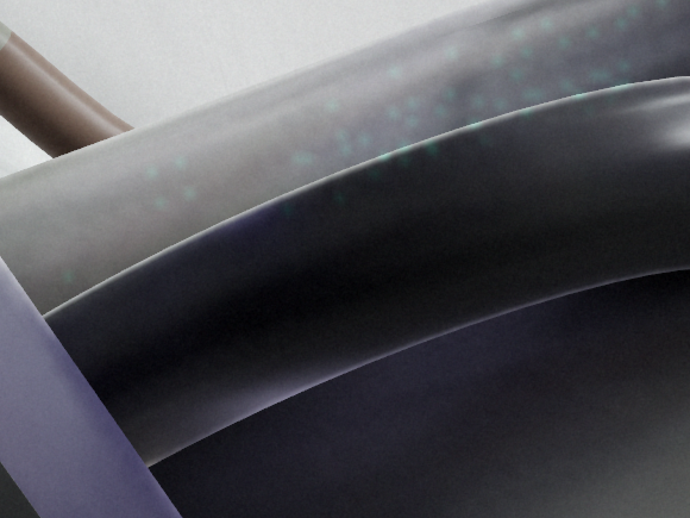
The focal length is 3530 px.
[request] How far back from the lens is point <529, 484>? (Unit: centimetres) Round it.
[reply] 41 centimetres
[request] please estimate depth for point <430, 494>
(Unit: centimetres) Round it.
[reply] 42 centimetres
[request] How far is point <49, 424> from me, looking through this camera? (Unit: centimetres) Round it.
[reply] 31 centimetres
